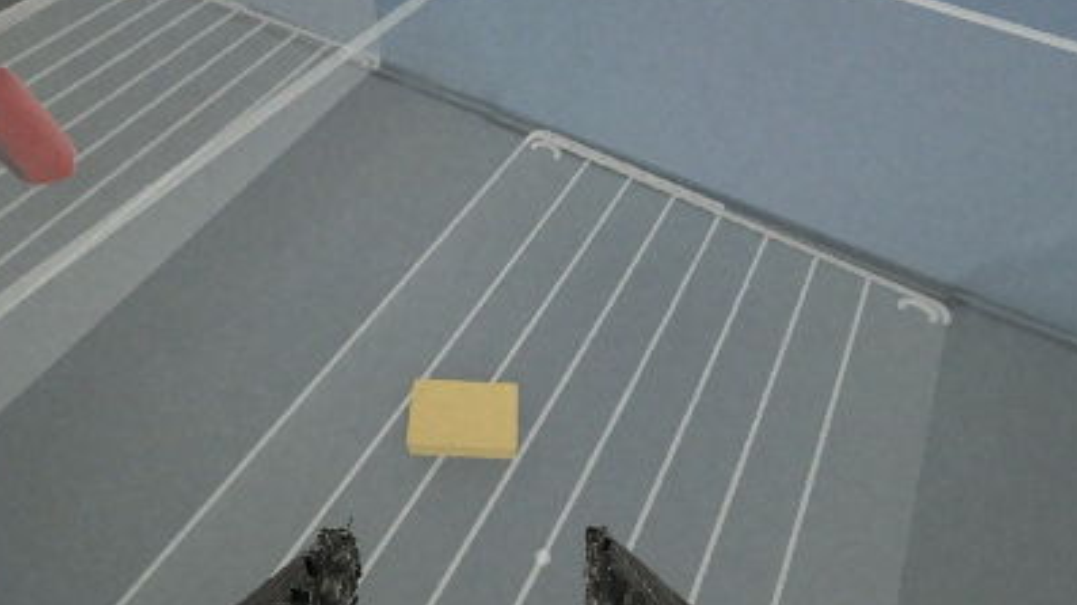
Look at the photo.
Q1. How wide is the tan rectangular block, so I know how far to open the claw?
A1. 2 cm.

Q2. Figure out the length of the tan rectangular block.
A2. 3 cm.

